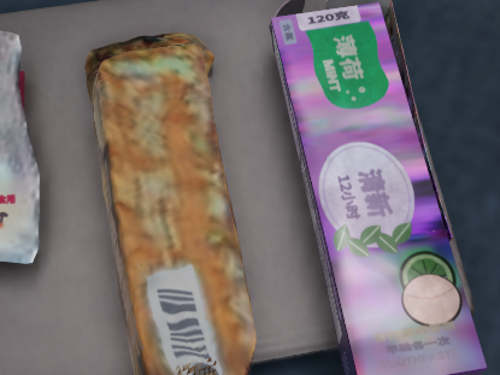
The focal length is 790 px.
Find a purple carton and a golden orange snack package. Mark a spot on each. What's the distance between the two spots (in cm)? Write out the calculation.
Purple carton: at (345, 113), depth ≈ 37.3 cm
Golden orange snack package: at (148, 104), depth ≈ 37.4 cm
Gap in the image plane ≈ 9.2 cm
Depth gap = 37.4 − 37.3 = 0.1 cm
Total distance = √(gap in the image plane² + depth gap²) = √(9.2² + 0.1²) = 9.2 cm
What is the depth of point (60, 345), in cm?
37.1
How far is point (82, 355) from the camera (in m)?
0.370
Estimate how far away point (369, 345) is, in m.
0.334
